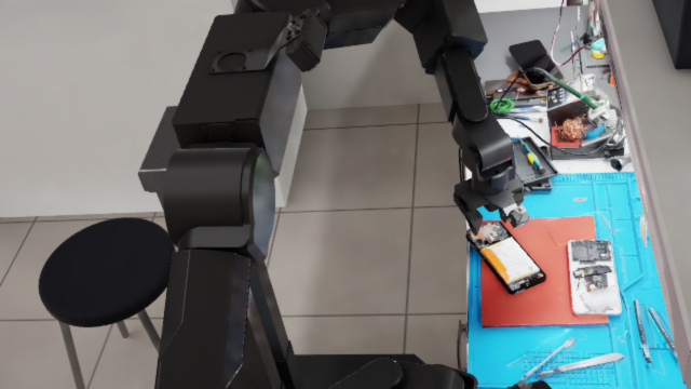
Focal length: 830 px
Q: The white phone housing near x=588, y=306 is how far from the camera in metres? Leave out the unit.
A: 1.36
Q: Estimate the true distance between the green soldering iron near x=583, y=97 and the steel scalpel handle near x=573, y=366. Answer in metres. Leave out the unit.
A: 0.54
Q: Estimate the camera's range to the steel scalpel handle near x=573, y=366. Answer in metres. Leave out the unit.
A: 1.28
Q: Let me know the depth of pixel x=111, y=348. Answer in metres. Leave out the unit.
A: 2.47
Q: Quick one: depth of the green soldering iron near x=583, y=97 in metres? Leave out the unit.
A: 1.57
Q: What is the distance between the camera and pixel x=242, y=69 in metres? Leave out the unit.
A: 1.09
